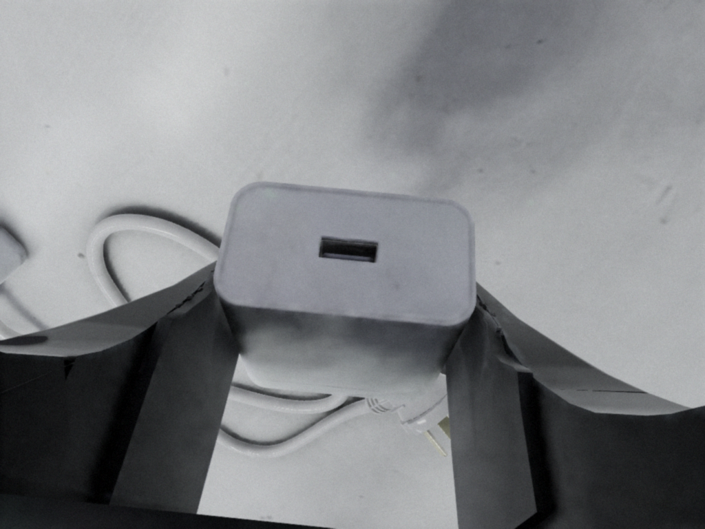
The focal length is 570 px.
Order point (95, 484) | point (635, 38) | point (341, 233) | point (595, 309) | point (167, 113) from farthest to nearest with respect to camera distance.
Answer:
point (595, 309) > point (167, 113) > point (635, 38) > point (341, 233) > point (95, 484)

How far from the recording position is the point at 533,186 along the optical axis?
0.208m

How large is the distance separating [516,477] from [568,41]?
14.2 cm

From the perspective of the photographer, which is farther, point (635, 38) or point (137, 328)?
point (635, 38)

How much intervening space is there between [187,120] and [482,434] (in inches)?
6.44

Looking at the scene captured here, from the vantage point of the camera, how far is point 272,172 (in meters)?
0.223

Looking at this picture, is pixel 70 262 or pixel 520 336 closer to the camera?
pixel 520 336

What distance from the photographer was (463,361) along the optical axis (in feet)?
0.406

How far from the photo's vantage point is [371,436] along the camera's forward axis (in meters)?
0.315

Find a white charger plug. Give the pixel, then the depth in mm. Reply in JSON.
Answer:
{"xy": [405, 300], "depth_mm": 117}

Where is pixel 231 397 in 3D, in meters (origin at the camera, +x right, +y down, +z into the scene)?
(-0.064, 0.070, 0.303)

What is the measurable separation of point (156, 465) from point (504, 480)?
5.8 centimetres

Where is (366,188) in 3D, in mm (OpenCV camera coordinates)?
(5, -29, 220)

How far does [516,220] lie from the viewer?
218 millimetres

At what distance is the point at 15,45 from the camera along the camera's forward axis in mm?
210

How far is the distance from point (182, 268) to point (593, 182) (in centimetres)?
17.7

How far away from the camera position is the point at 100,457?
0.081 metres

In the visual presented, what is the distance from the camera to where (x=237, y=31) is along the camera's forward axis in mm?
192
